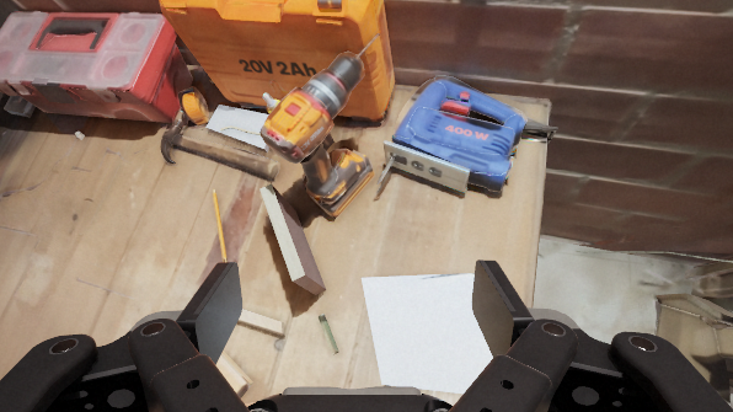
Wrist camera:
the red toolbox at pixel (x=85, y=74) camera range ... 26.5 inches.
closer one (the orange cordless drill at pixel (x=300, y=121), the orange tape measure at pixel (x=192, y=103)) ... The orange cordless drill.
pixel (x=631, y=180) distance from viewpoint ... 33.6 inches.
